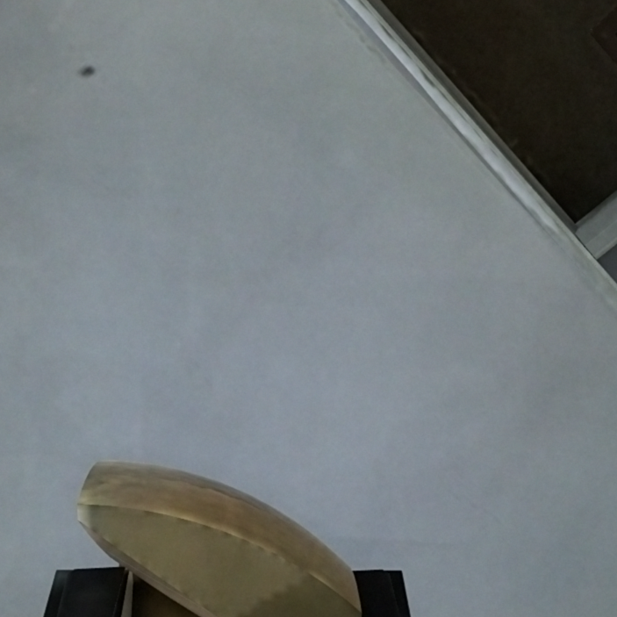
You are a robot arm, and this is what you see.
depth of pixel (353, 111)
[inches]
about 7 inches
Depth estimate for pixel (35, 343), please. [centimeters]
about 19 centimeters
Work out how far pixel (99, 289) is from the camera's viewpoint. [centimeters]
about 19 centimeters
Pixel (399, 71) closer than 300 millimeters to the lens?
yes
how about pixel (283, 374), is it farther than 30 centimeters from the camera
no
